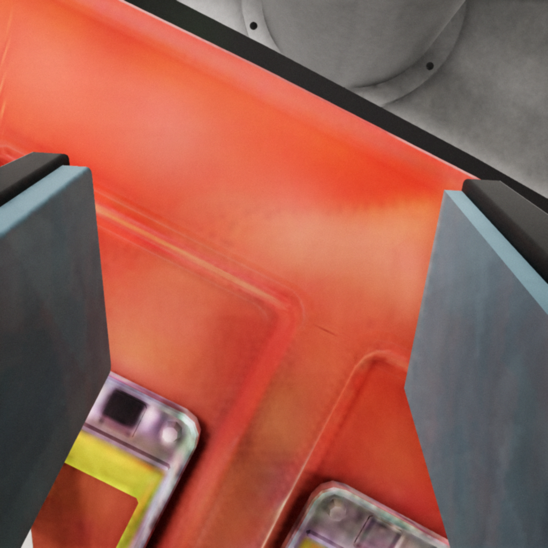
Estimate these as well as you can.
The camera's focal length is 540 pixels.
How much do the fingers need to go left or right to get in line with the point at column 117, row 337?

0.031 m left or so.

which way in the cam pic up or down so the jaws face the point at column 117, row 337

I'd say down.

Give the lateral move that would center the gripper on the point at column 180, row 284.

Roughly 0.019 m left.

